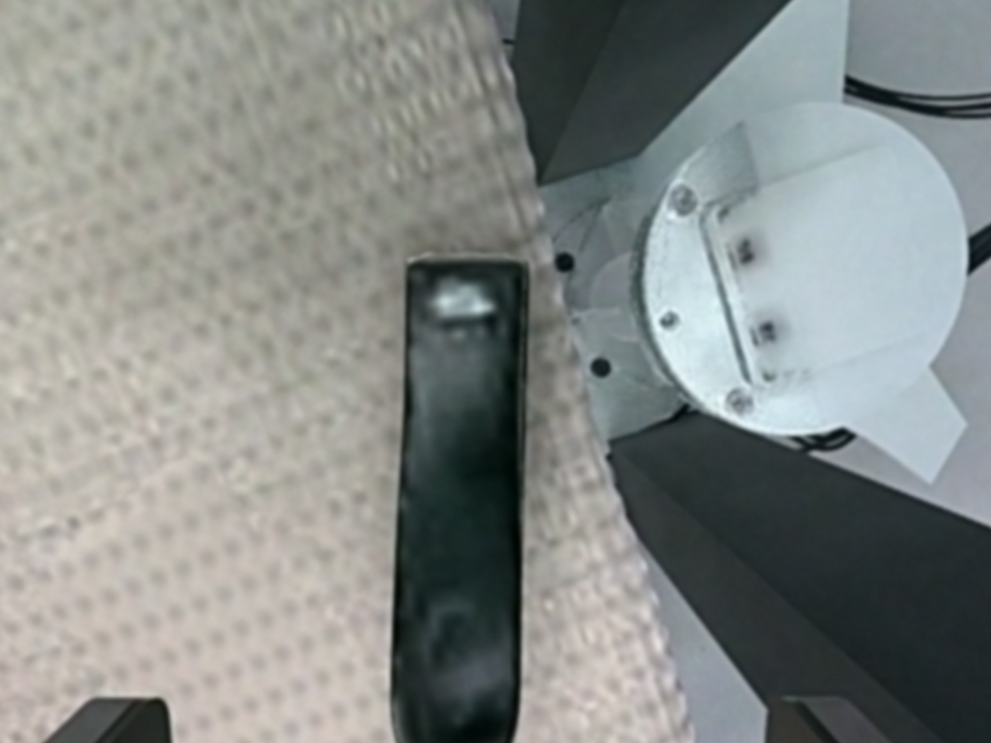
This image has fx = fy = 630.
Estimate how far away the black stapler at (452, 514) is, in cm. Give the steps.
True size ~ 2.7 cm
Endpoints: (396, 513), (524, 516)
Size in pixels = sqrt((524 - 396)**2 + (516 - 513)**2) = 128 px
Depth = focal length * true size / size in pixels = 630 * 2.7 / 128 = 13.3 cm
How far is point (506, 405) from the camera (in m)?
0.14
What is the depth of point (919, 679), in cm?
29.0
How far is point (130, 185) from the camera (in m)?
0.16
